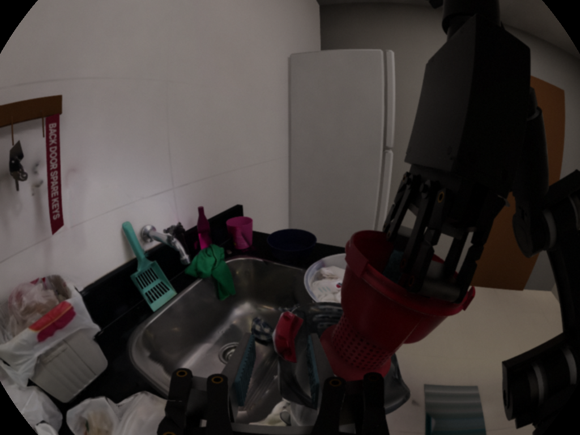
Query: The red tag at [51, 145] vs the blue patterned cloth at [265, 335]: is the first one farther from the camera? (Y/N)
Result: N
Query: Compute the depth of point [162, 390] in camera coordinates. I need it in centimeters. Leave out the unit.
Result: 28.7
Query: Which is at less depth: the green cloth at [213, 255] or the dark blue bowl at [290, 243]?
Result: green cloth
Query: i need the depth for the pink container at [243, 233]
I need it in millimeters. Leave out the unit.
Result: 775
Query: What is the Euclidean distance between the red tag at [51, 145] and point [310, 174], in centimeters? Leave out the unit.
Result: 123.0
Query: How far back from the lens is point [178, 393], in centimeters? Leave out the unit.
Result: 7.6
